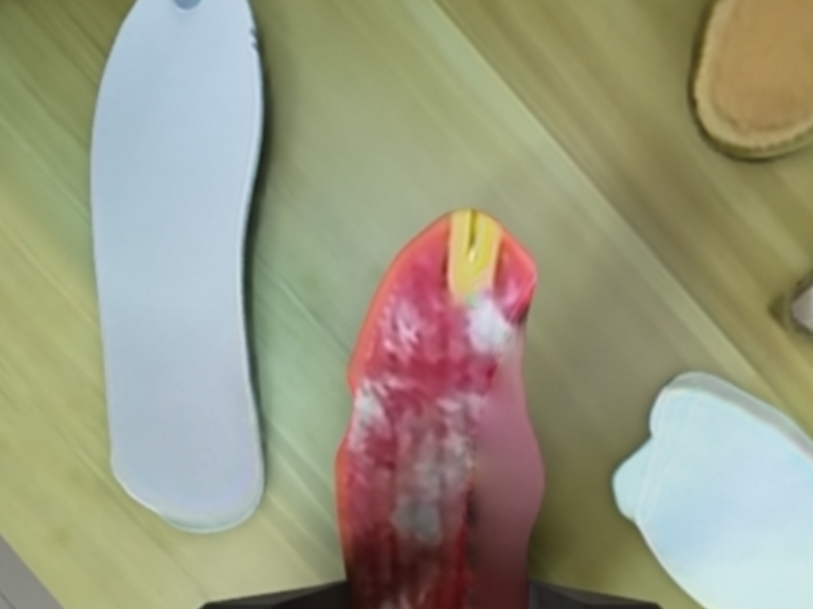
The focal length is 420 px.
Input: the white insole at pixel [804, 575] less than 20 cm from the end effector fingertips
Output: yes
